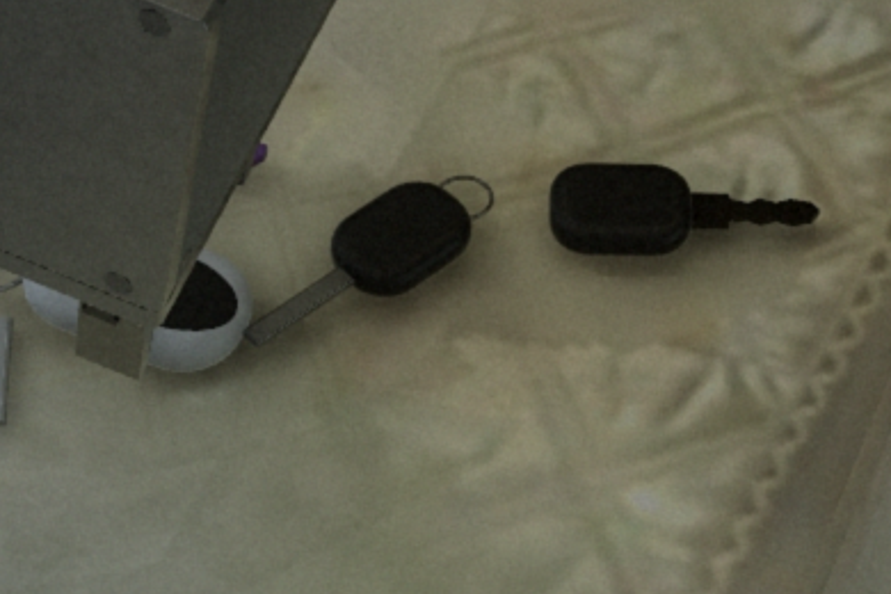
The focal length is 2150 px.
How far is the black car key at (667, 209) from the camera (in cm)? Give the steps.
Physical size ≈ 6.8 cm
Edge pixels: (548, 209), (820, 209)
Size in the image = 820 − 548 = 272 px
Depth = focal length × physical size ÷ size in the image = 2150 × 6.8 ÷ 272 = 53.8 cm
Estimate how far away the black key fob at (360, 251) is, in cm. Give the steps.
Physical size ≈ 2.3 cm
Edge pixels: (340, 222), (390, 296)
Size in the image = √((390 − 340)² + (296 − 222)²) = 89 px
Depth = focal length × physical size ÷ size in the image = 2150 × 2.3 ÷ 89 = 55.6 cm
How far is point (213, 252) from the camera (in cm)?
51.8
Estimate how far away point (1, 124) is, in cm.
34.9
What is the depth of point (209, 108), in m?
0.342
